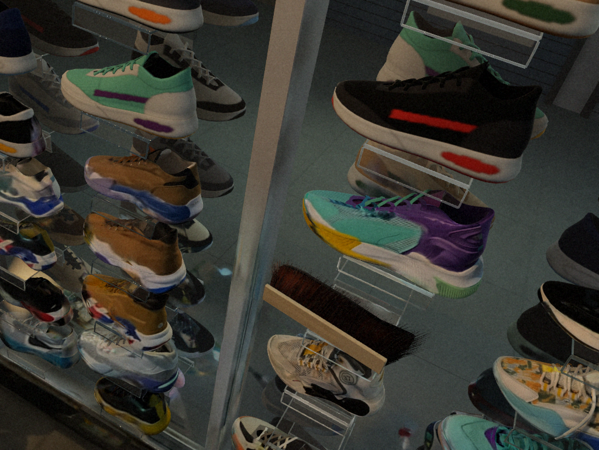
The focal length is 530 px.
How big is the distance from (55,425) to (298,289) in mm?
1084

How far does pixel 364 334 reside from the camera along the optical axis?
777mm

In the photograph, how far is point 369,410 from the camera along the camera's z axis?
879 mm

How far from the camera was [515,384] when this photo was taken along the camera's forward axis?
0.729 meters

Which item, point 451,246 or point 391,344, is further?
point 391,344

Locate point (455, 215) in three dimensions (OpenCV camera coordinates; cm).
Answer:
(20.0, -1.2, 67.4)

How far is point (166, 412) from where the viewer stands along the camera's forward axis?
52.12 inches

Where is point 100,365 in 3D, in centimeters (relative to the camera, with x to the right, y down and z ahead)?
(-45.1, 31.8, 118.9)

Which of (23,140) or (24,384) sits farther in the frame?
(24,384)

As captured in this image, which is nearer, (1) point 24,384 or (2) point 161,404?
(2) point 161,404

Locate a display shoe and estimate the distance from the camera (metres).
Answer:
(148, 101), 0.778 metres

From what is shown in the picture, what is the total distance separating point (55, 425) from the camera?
150.5 cm

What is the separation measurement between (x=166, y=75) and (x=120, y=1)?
138mm

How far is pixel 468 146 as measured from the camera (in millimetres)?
567

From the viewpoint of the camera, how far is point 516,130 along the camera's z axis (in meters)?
0.547

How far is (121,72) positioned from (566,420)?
79.3cm

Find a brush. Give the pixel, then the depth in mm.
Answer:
[328,309], 798 mm

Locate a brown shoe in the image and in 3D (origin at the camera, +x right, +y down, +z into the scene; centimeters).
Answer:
(172, 181), at (-20.6, -7.0, 85.7)

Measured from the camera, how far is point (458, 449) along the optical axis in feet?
2.696

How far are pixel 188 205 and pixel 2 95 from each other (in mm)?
415
